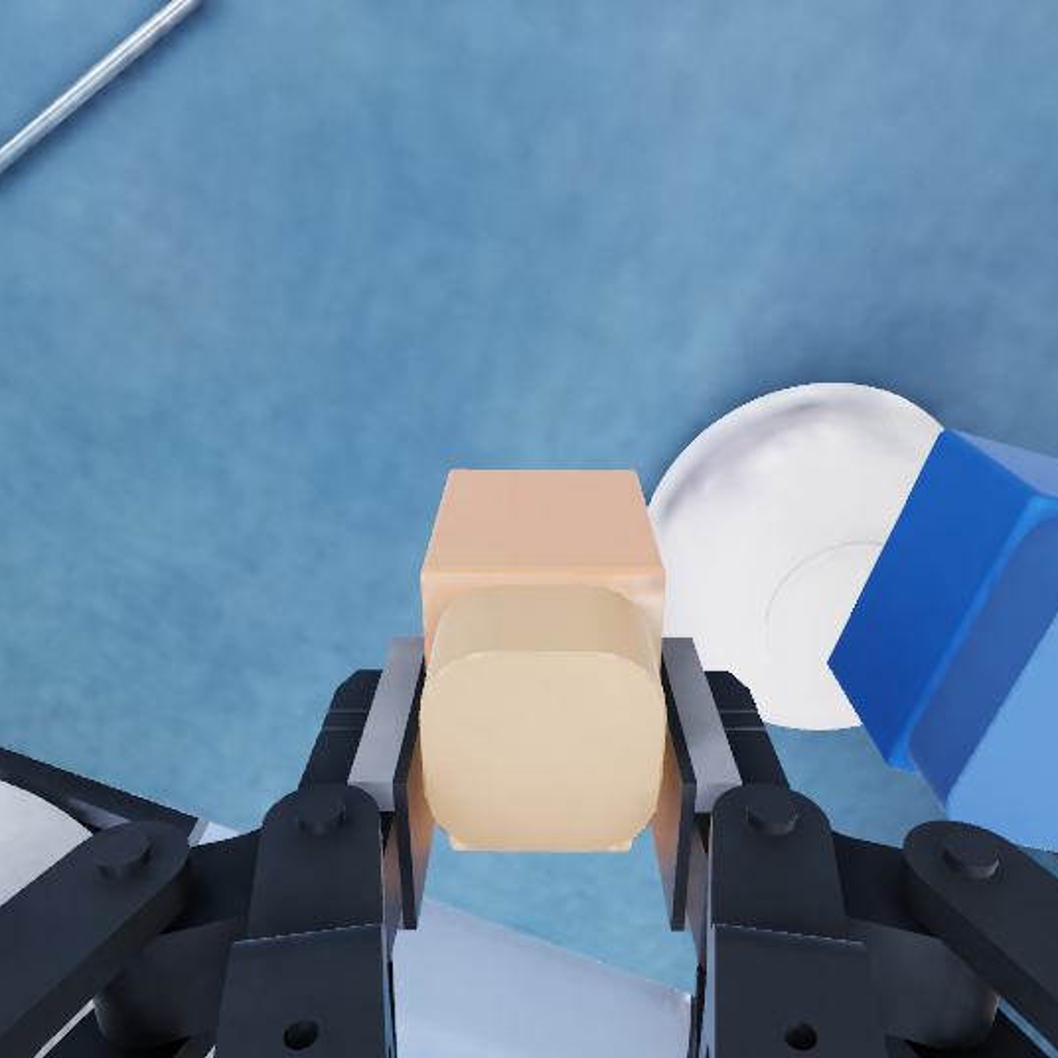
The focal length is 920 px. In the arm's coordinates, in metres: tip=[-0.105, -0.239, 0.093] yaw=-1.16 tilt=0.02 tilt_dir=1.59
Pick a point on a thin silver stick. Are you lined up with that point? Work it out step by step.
Thin silver stick: pixel (109, 62)
Spot straight below the gripper: (551, 404)
Offset right in the picture ~ -0.125 m
Offset up in the picture ~ 0.098 m
Picture right, in the arm's axes = (cos(yaw), sin(yaw)) = (cos(-1.16), sin(-1.16)) = (0.399, -0.917)
Picture up, in the arm's axes = (-sin(yaw), cos(yaw)) = (0.917, 0.399)
Move = offset right * picture right + offset up * picture up = -0.125 * (0.399, -0.917) + 0.098 * (0.917, 0.399) = (0.040, 0.154) m
Goal = tip + move = (-0.105, -0.239) + (0.040, 0.154) = (-0.065, -0.085) m
Distance to move = sqrt(0.040**2 + 0.154**2) = 0.159 m
Lined up (within 0.02 m)? 0.159 >= 0.02, so no
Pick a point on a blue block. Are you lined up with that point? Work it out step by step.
Blue block: pixel (1053, 717)
Spot straight below the gripper: (551, 404)
Offset right in the picture ~ 0.090 m
Offset up in the picture ~ -0.016 m
Picture right, in the arm's axes = (cos(yaw), sin(yaw)) = (cos(-1.16), sin(-1.16)) = (0.399, -0.917)
Picture up, in the arm's axes = (-sin(yaw), cos(yaw)) = (0.917, 0.399)
Move = offset right * picture right + offset up * picture up = 0.090 * (0.399, -0.917) + (-0.016) * (0.917, 0.399) = (0.021, -0.089) m
Goal = tip + move = (-0.105, -0.239) + (0.021, -0.089) = (-0.084, -0.328) m
Distance to move = sqrt(0.021**2 + (-0.089)**2) = 0.091 m
Lined up (within 0.02 m)? 0.091 >= 0.02, so no
